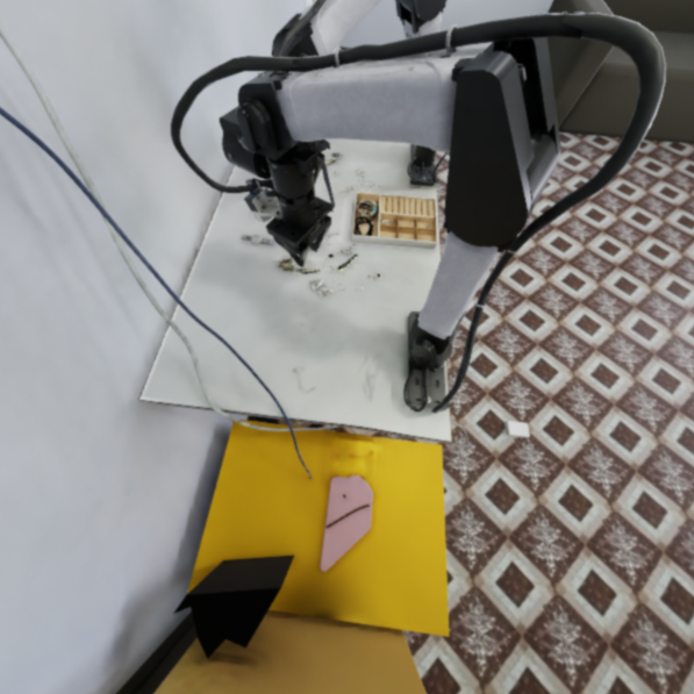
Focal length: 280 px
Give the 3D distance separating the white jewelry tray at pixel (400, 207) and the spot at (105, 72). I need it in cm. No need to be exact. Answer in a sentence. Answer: I'd say 60 cm.
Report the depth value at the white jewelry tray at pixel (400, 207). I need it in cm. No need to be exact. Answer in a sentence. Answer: It's roughly 70 cm from the lens.
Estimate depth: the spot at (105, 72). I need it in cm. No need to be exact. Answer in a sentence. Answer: Its depth is about 36 cm.
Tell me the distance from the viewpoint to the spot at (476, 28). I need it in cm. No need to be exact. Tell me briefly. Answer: Looks like 16 cm.
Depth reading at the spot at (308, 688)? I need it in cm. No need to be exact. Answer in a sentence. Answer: The spot at (308, 688) sits about 56 cm away.
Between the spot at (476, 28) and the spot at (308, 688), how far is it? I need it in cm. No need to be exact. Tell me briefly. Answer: Looks like 93 cm.
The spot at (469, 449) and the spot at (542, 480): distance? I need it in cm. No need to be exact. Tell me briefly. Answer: 31 cm or so.
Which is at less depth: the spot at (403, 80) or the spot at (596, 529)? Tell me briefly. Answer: Should be the spot at (403, 80).
